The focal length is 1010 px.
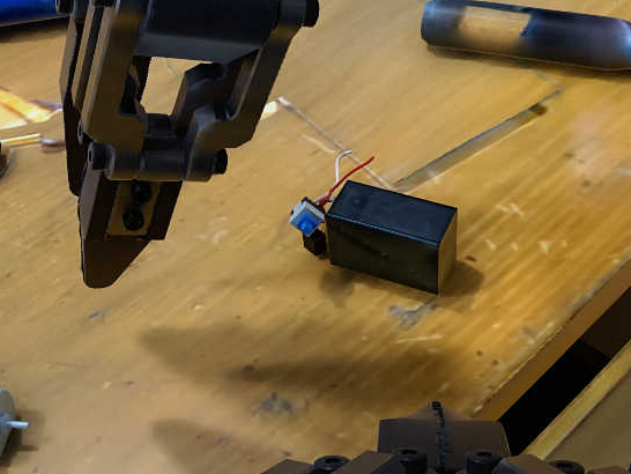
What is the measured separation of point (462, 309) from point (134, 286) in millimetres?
110

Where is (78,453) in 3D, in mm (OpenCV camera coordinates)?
(-70, 64, 298)

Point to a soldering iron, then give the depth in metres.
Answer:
(469, 31), 0.405 metres

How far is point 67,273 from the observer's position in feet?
1.142

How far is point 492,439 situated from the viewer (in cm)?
18.9

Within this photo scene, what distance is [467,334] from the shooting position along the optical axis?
31.7cm

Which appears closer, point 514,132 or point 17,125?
point 514,132

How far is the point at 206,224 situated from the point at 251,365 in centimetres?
6.6

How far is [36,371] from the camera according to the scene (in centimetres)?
32.0

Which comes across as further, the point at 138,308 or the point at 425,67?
the point at 425,67

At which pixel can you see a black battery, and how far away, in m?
(399, 243), 0.317 m

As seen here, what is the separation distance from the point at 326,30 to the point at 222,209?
11.4 centimetres

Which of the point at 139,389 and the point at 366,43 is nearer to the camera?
the point at 139,389

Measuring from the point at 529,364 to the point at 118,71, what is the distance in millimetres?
171

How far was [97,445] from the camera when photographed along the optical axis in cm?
29.9

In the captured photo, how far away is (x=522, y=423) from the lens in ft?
1.323

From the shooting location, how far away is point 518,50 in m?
0.402

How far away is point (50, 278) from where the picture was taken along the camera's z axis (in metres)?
0.347

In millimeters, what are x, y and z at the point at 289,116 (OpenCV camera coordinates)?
(-10, -48, 398)
